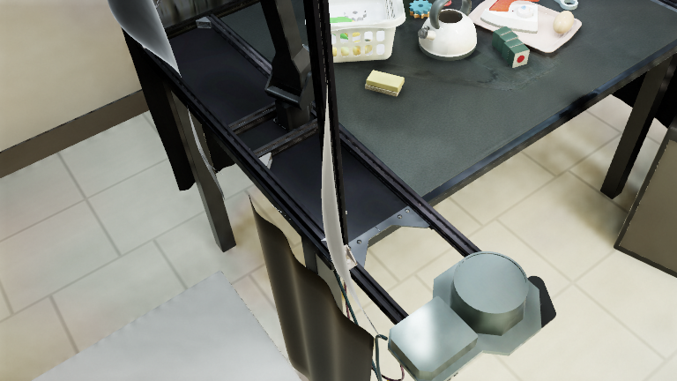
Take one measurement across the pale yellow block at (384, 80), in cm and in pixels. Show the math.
Physical size ≈ 7.4 cm
Opposite edges: (368, 76), (402, 85)
Size in the image = √((402 - 368)² + (85 - 76)²) = 35 px
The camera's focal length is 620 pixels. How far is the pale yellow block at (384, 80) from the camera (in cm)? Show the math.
Depth = focal length × physical size / size in the image = 620 × 7.4 / 35 = 131.1 cm
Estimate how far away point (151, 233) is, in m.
2.029
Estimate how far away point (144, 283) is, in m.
1.898
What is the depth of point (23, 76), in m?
2.076
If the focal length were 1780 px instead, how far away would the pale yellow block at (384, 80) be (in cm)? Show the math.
Depth = focal length × physical size / size in the image = 1780 × 7.4 / 35 = 376.3 cm
